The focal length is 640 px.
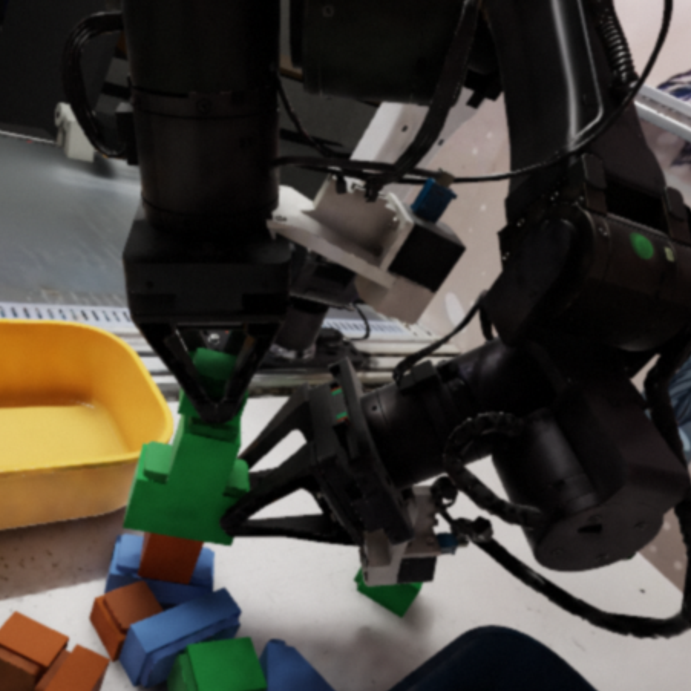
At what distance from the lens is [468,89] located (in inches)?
19.20

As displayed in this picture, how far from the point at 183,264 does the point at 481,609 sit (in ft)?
1.270

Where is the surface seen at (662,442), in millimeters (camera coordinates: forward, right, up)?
(293, 140, -44)

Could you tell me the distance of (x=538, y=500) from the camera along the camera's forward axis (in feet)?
0.941

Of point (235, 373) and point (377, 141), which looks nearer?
point (235, 373)

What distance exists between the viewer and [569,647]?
501 mm

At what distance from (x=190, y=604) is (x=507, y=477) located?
19.5cm

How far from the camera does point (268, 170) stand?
0.863 feet

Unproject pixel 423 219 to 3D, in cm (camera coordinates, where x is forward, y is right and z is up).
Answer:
(30.1, 3.5, 5.6)

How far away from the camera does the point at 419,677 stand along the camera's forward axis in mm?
335

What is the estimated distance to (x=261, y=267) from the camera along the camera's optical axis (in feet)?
0.818

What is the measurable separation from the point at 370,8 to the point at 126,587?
31.9 centimetres

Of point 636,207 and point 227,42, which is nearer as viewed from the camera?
point 227,42

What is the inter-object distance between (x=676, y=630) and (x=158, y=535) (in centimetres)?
27.8

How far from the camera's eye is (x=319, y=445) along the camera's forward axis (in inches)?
13.07

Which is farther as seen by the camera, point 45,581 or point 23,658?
point 45,581

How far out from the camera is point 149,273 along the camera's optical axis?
243 mm
